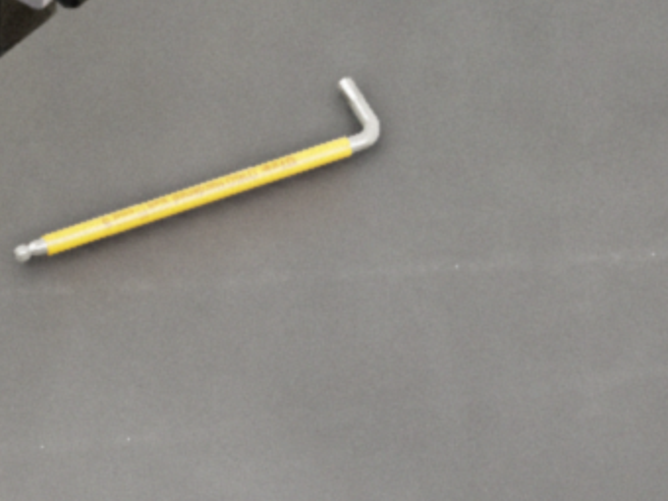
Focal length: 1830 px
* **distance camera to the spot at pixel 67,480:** 64.7 cm.
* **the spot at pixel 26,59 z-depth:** 75.1 cm.
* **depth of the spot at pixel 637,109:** 77.8 cm.
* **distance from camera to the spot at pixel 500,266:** 72.2 cm.
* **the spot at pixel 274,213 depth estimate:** 72.3 cm.
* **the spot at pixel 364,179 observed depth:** 73.8 cm.
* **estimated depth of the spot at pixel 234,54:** 76.7 cm.
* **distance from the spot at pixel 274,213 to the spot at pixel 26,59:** 12.3 cm.
